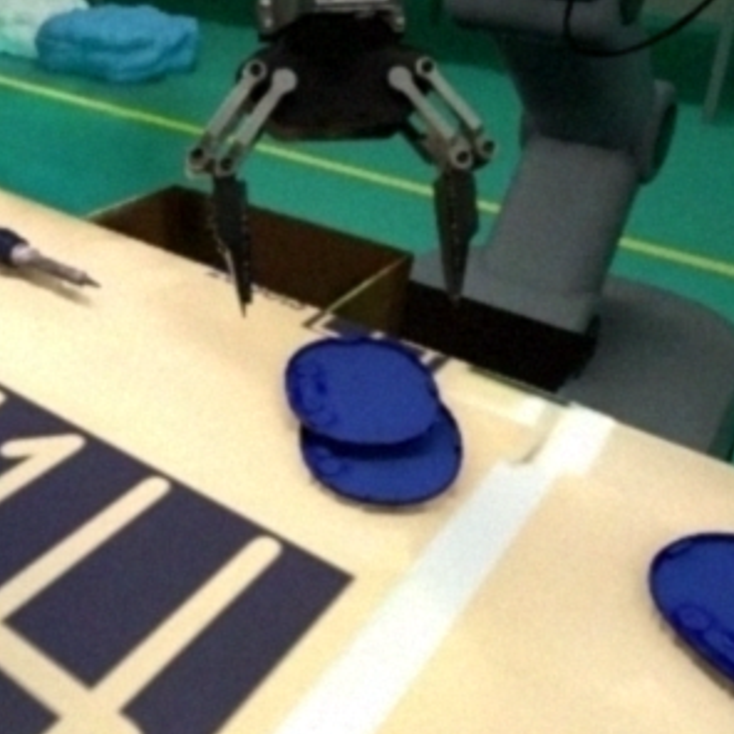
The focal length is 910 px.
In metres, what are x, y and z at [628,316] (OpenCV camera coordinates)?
(0.402, -0.086, 1.483)

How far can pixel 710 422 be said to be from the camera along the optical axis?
50.67 inches

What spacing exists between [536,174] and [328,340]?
3.255 feet

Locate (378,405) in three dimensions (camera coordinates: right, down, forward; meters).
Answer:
(0.004, 0.015, 0.394)

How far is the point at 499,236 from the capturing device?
4.414ft

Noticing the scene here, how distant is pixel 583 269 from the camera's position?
130.2cm

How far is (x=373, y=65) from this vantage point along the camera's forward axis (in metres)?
0.40

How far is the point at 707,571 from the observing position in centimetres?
33.6

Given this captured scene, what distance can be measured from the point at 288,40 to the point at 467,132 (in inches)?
3.57

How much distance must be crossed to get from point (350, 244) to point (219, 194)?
0.891 feet

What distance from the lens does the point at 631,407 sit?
1269 millimetres

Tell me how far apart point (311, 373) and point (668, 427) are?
3.064 feet

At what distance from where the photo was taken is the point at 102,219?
0.66 m

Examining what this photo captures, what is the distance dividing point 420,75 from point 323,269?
11.18 inches

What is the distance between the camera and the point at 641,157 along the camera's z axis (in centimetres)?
132.3

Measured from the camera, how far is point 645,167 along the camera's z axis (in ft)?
4.39

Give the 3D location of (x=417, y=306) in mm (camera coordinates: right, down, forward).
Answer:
(58, -75, 1093)
